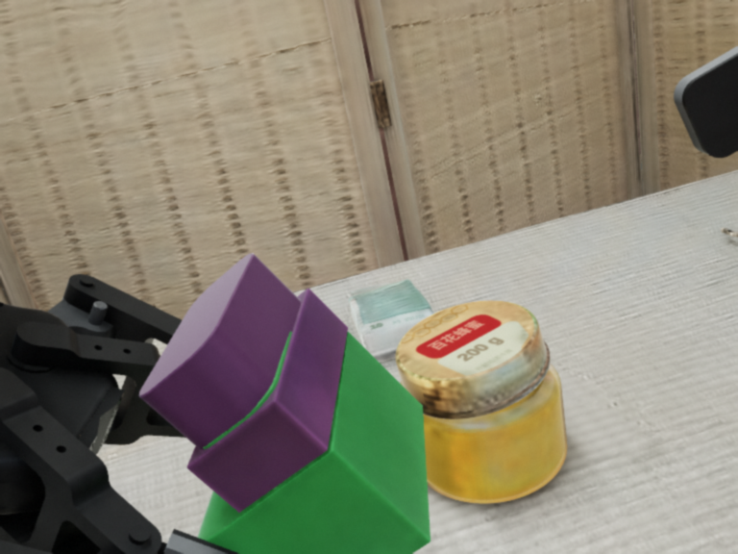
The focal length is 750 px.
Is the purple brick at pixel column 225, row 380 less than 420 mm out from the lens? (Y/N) Y
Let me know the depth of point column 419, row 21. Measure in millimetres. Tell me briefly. I'd estimate 798 mm.
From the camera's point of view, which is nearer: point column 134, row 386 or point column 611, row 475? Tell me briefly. That would be point column 134, row 386.
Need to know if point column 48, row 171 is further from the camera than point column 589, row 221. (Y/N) Y
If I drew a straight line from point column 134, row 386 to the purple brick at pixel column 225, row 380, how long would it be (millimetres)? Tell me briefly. Just about 78 mm.
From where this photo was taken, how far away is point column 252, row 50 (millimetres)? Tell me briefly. Around 763 mm.
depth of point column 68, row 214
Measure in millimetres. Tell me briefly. Looks like 860 mm.
